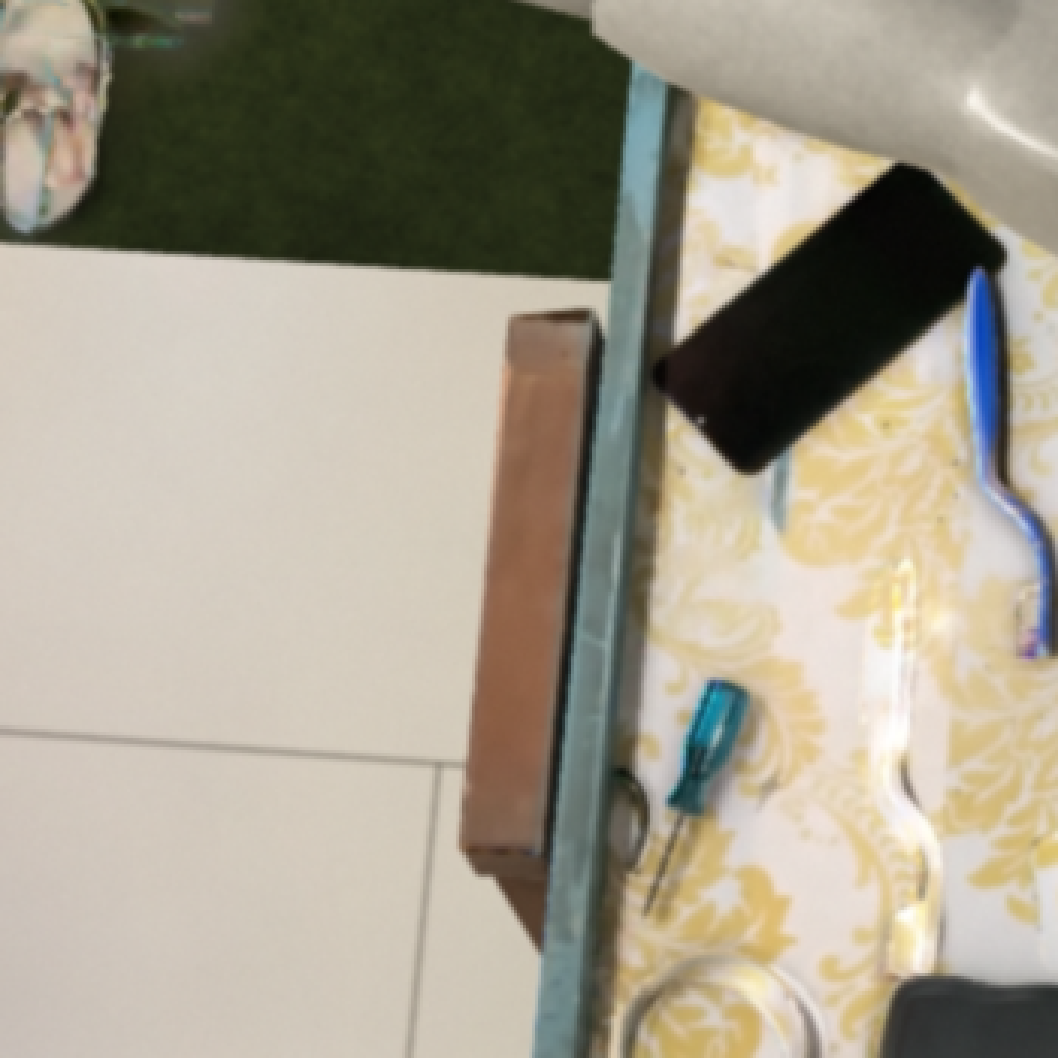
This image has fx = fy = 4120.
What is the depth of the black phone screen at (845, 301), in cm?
192.9
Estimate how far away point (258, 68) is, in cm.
266.0
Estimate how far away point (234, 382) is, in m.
2.420
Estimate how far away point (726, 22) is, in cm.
159.6
